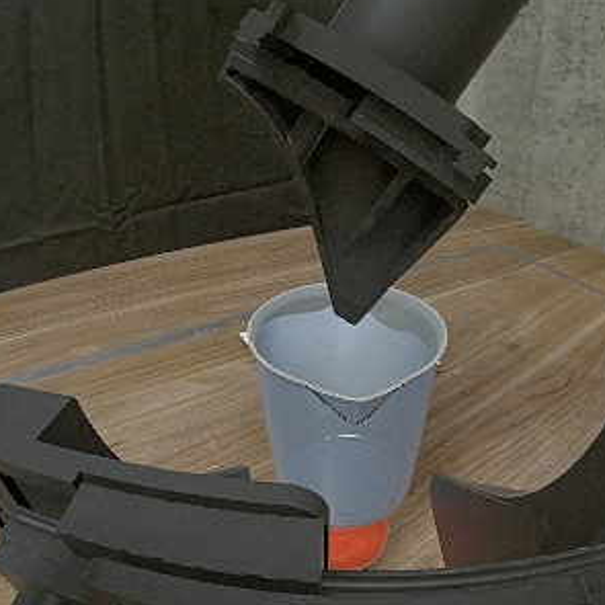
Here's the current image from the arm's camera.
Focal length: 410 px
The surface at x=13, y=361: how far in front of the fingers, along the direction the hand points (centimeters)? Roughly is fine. Approx. 17 cm
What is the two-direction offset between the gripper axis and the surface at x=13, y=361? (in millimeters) Left 372 mm; down 87 mm
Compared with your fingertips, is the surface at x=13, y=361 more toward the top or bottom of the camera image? Top
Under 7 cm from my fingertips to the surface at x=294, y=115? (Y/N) N
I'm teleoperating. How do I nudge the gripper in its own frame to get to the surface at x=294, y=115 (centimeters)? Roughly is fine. Left 2 cm; up 13 cm; forward 5 cm
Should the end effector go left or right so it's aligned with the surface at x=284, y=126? Left
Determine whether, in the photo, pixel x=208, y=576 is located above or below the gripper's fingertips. Below
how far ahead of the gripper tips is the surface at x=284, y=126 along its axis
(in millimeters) Approx. 47 mm
